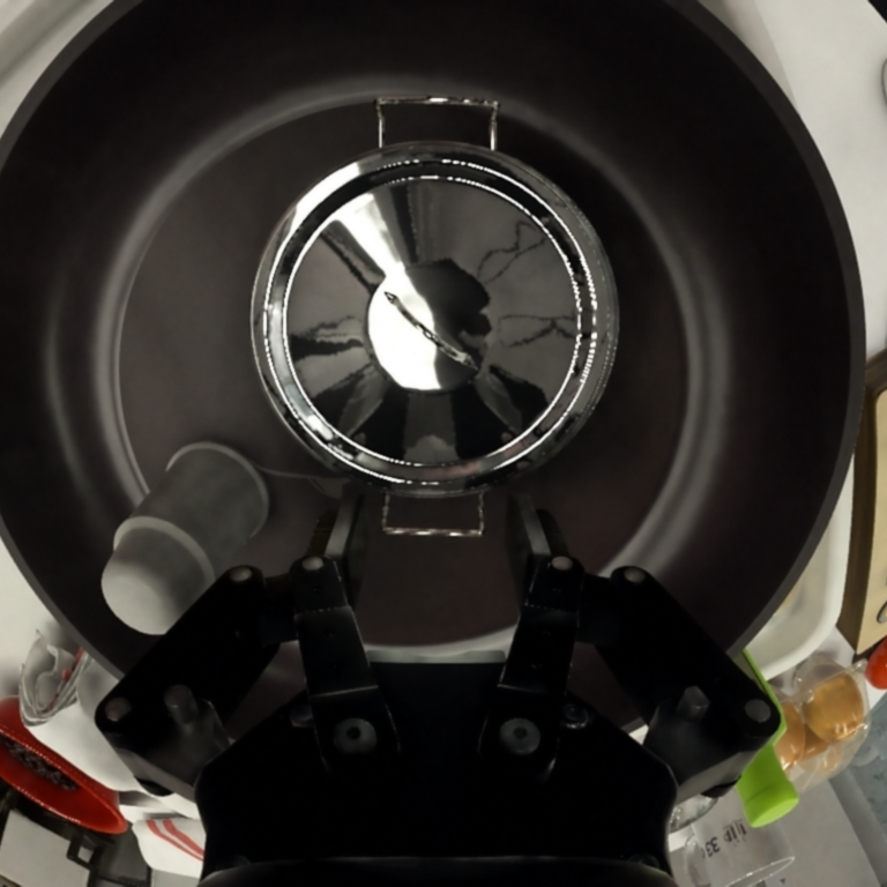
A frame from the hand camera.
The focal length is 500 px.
fingertip-to-surface at x=261, y=74 displacement - 5.6 centimetres left, then 15.0 centimetres up, then 1.4 centimetres forward
the surface at x=92, y=255 horizontal side vs hand - left
vertical gripper jog to the surface at x=92, y=255 in wrist frame - 9.6 centimetres up
the surface at x=92, y=255 ahead of fingertips along the tool axis - 1.4 centimetres
